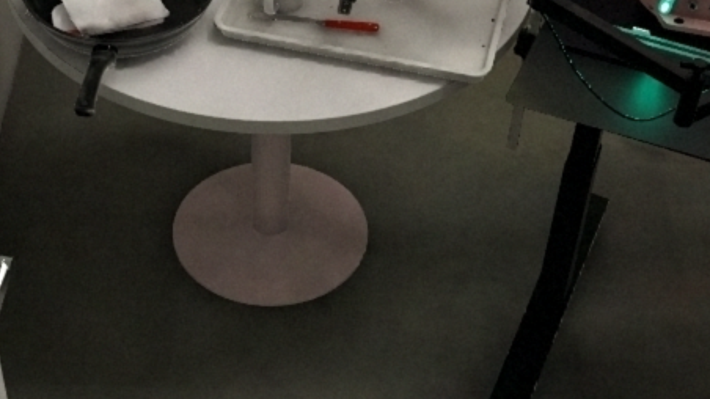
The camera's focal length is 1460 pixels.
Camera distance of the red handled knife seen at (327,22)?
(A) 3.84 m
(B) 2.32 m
B
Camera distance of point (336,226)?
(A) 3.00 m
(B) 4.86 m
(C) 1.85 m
A
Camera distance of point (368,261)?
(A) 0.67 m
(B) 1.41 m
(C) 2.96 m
C
